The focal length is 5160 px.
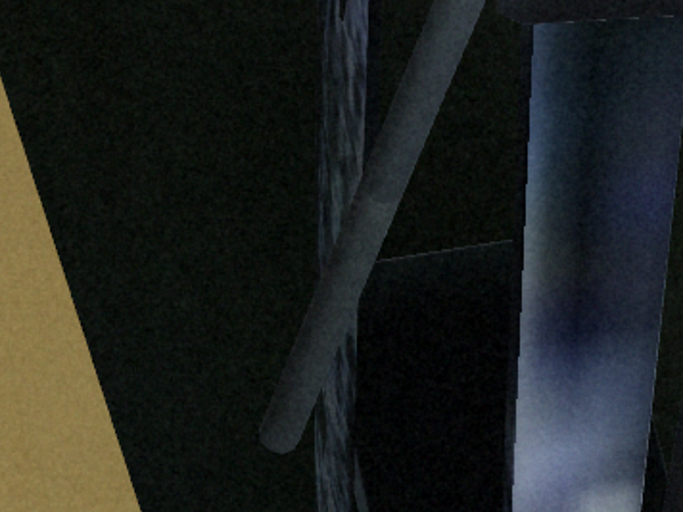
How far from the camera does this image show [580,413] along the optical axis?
2.050ft

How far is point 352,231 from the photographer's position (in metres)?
0.525

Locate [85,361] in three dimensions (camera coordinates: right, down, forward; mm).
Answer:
(-21, 9, 423)

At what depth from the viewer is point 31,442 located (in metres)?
0.419

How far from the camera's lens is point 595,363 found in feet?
2.016

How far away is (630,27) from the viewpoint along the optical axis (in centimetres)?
54.9

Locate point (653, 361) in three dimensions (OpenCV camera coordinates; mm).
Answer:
(37, 13, 617)

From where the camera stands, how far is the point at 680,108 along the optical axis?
0.565m

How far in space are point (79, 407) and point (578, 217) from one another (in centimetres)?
17.0

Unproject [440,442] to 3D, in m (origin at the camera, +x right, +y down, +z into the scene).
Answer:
(0.028, 0.052, 1.451)

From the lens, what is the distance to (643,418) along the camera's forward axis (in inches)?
24.78

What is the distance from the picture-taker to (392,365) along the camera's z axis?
1462 mm

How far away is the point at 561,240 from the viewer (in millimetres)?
586
